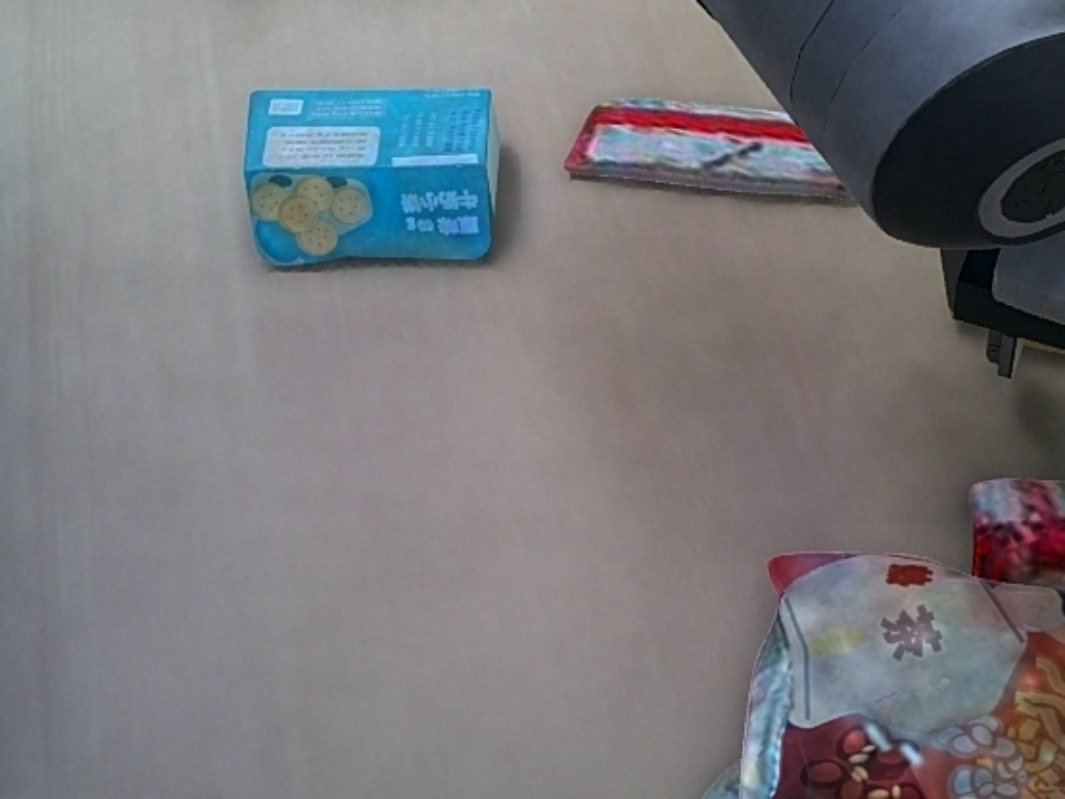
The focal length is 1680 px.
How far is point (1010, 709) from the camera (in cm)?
62.2
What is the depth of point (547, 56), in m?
0.93
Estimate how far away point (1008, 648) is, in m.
0.64
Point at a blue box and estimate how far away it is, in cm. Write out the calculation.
Location: (402, 141)
Endpoints: (244, 178), (496, 174)
Apparent size = sqrt((496 - 244)**2 + (178 - 174)**2) = 252 px
Real size ~ 12.2 cm
Distance from the camera = focal length * real size / apparent size = 1680 * 12.2 / 252 = 81.3 cm
